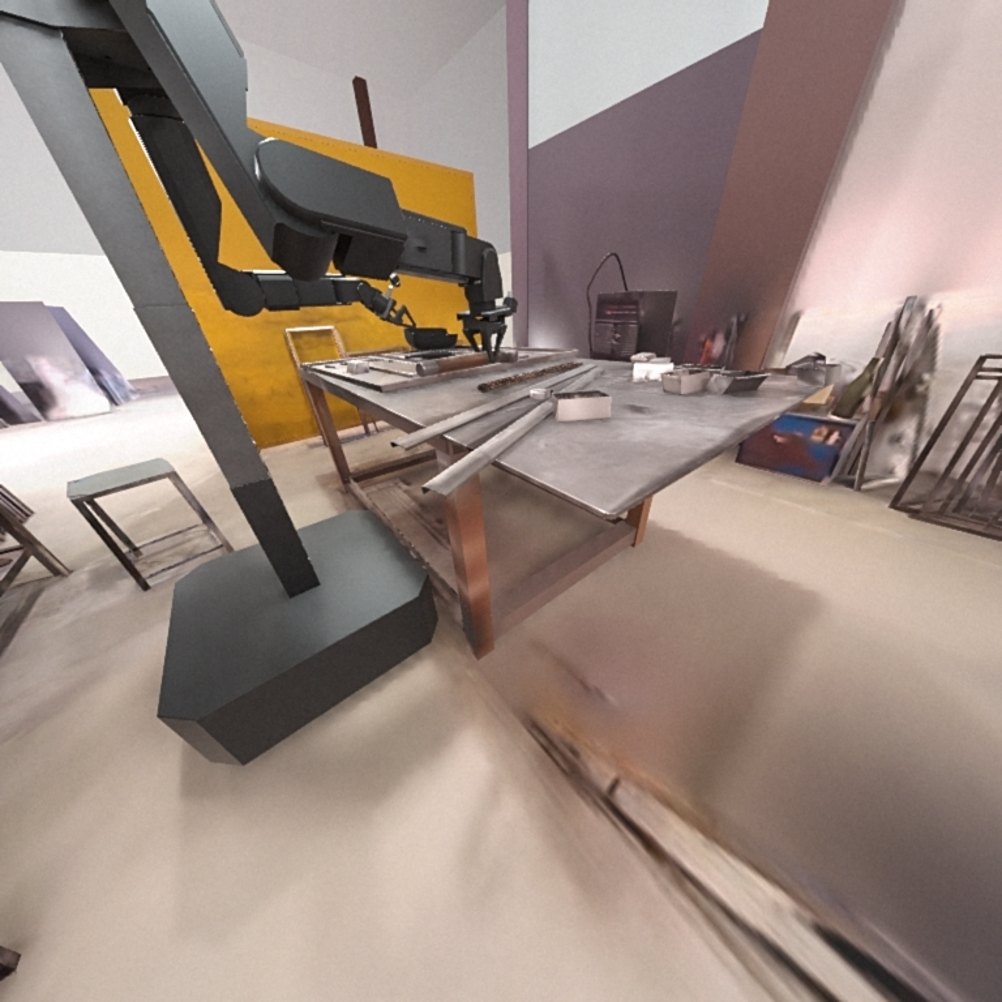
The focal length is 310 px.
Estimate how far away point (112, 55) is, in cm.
49.7
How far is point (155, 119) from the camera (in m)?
0.607
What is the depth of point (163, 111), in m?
0.609
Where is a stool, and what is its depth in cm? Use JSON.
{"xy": [82, 489], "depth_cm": 113.8}
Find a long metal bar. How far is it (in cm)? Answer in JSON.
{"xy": [444, 484], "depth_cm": 37.3}
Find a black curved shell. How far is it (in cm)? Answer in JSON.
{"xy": [412, 335], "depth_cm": 166.8}
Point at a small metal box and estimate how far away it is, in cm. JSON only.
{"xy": [570, 403], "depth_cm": 57.6}
